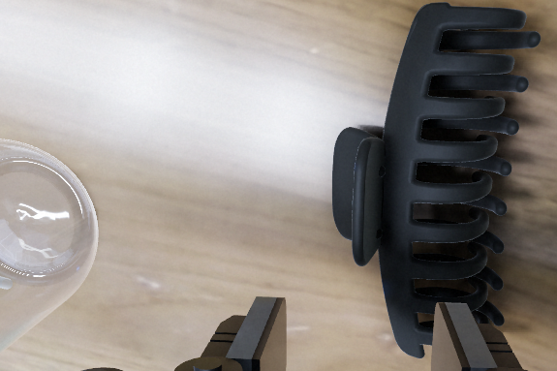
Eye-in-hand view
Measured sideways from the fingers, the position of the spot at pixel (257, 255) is 4 cm to the left.
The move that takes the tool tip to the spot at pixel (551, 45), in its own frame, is 6 cm to the right, 7 cm up and 9 cm forward.
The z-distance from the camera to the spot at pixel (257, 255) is 24 cm.
